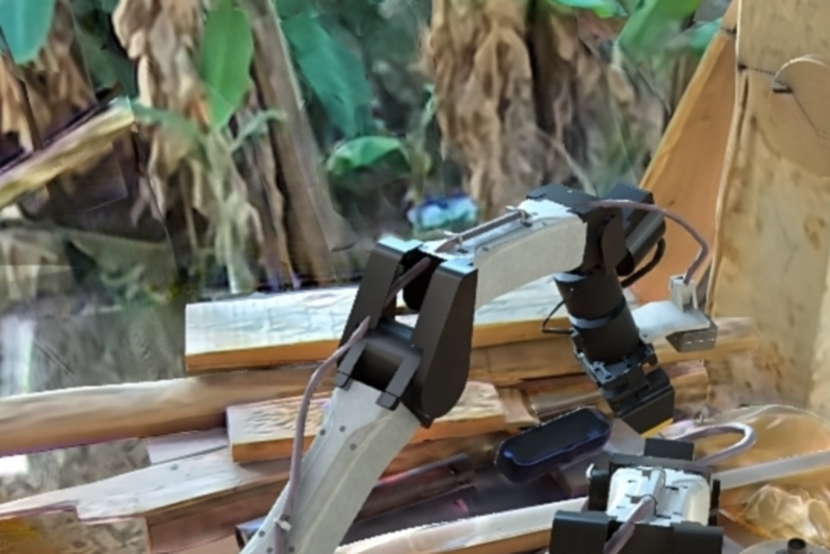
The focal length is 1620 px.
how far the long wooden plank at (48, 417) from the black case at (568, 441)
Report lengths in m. It's about 0.52 meters.
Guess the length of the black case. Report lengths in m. Looks like 0.13 meters.
